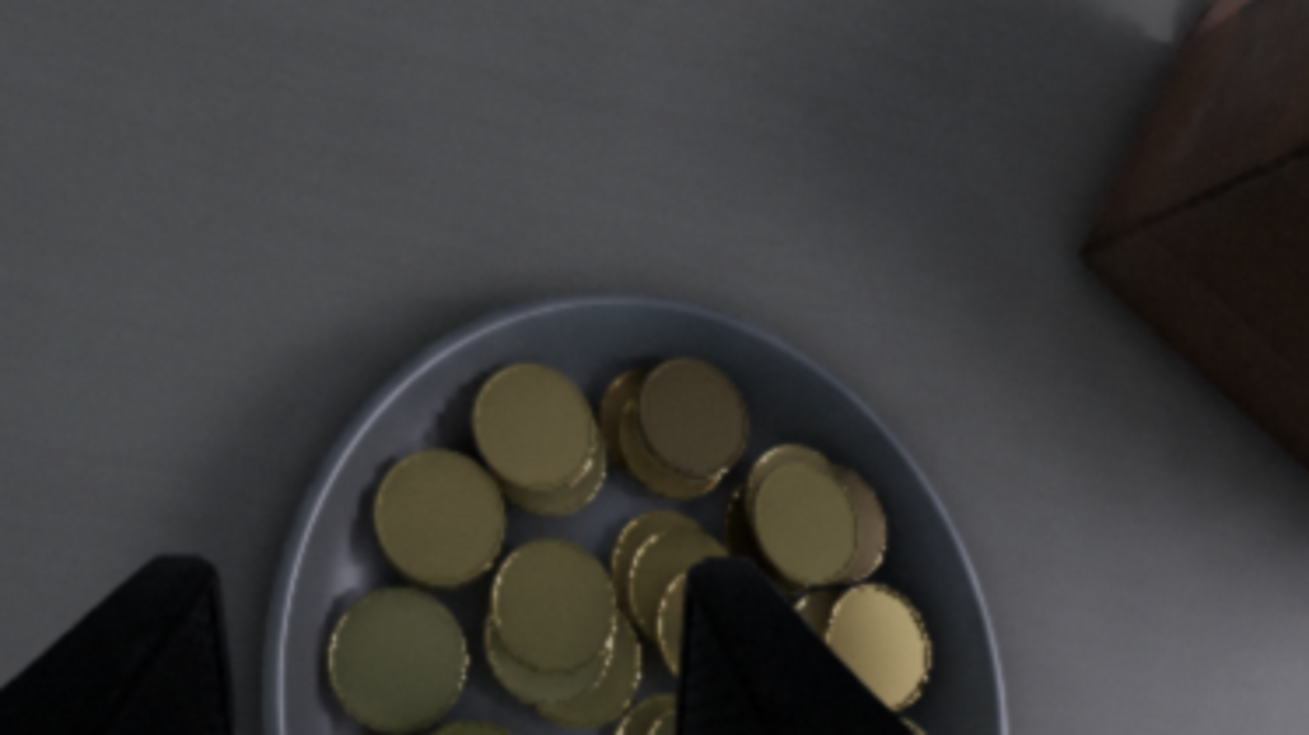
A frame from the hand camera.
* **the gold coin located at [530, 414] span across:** 1.3 in
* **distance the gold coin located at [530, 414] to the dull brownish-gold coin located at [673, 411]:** 1.7 in
